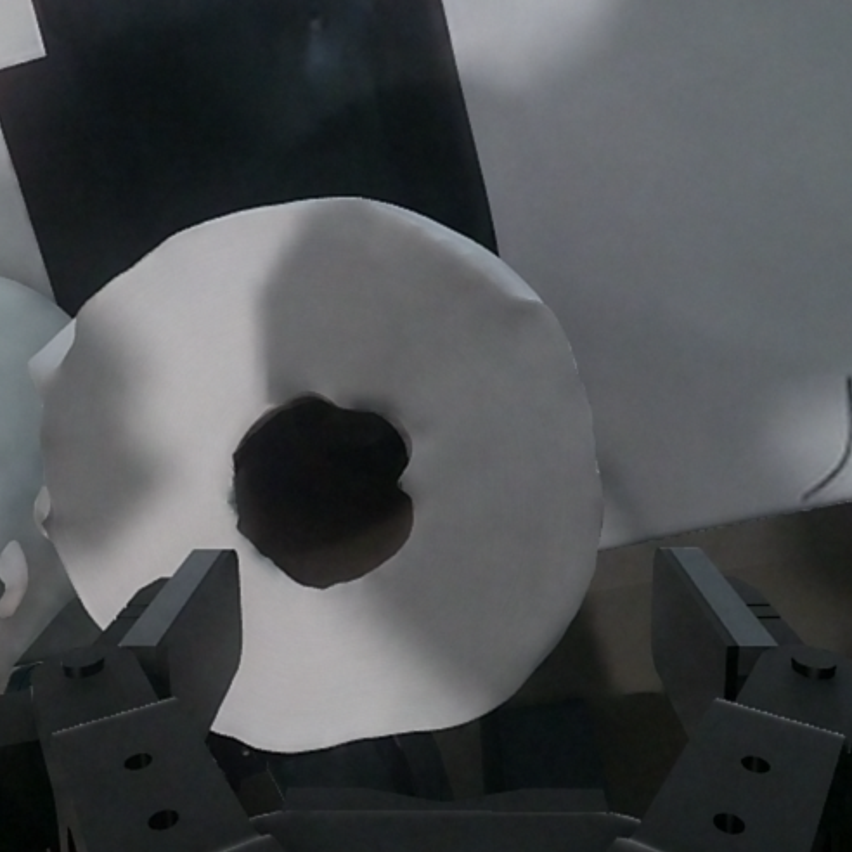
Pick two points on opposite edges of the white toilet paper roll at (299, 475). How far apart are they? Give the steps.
True size ≈ 12.9 cm
Edges: (34, 519), (593, 428)
Size in pixels = √((593 - 34)² + (519 - 428)²) = 566 px
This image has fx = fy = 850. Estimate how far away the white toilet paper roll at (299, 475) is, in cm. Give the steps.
Distance = focal length · true size / size in pixels = 850 · 12.9 / 566 = 19.4 cm
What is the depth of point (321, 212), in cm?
18.4
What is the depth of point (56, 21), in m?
0.276
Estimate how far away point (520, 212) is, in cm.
28.3
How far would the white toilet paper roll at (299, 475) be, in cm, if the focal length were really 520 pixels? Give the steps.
Distance = focal length · true size / size in pixels = 520 · 12.9 / 566 = 11.9 cm
